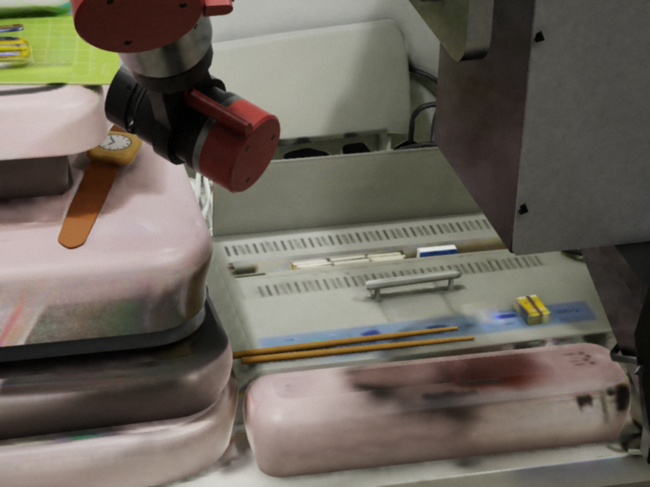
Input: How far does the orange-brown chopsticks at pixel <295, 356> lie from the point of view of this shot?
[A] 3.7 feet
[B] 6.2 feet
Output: [B] 6.2 feet
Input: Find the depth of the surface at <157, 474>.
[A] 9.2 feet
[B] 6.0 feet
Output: [B] 6.0 feet
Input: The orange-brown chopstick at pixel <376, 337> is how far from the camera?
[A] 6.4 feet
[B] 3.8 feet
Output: [A] 6.4 feet
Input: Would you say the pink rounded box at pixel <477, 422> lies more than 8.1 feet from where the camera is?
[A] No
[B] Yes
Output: [A] No
